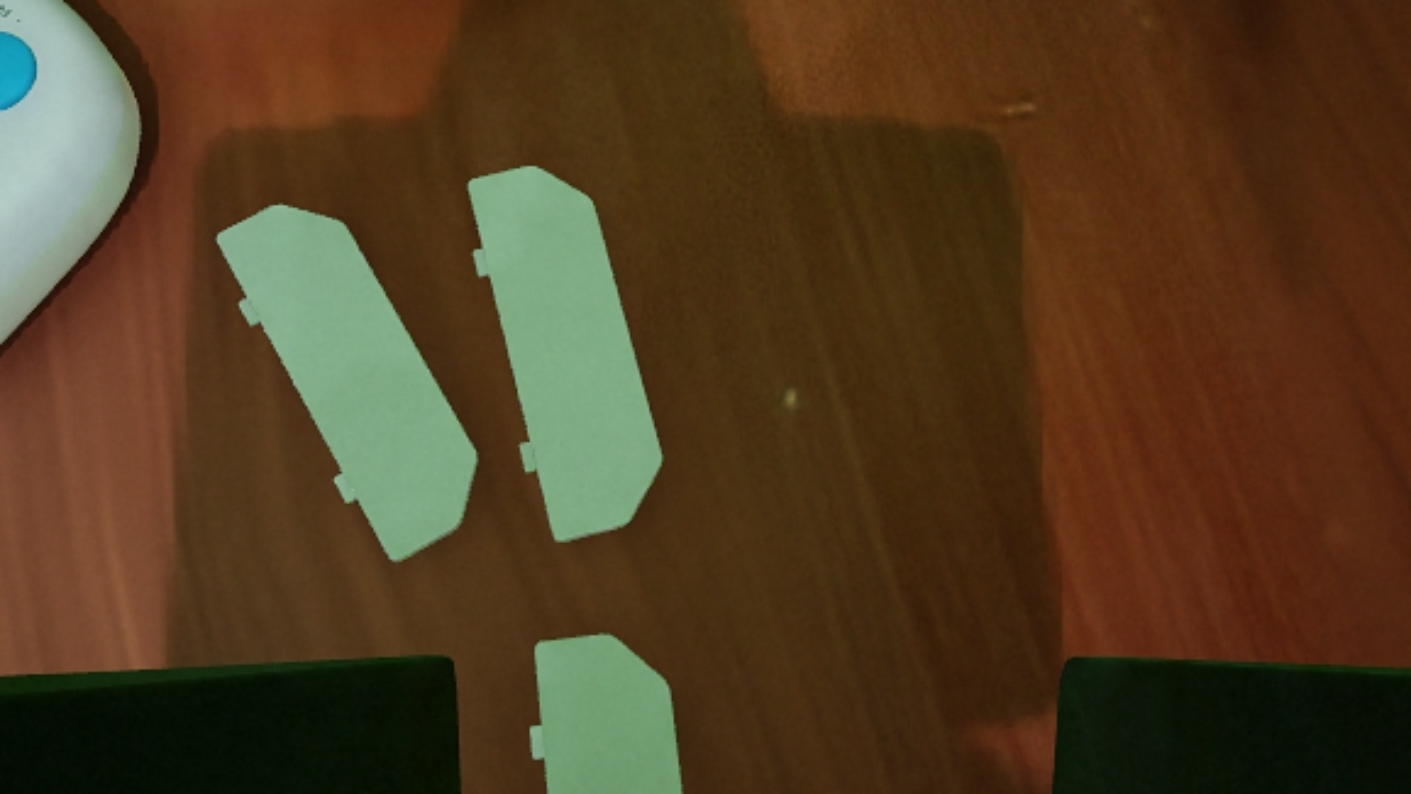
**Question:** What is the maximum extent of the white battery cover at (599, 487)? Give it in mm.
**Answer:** 52

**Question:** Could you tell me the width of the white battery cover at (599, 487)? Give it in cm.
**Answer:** 1.6

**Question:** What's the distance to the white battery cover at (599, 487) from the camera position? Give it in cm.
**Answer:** 17.6

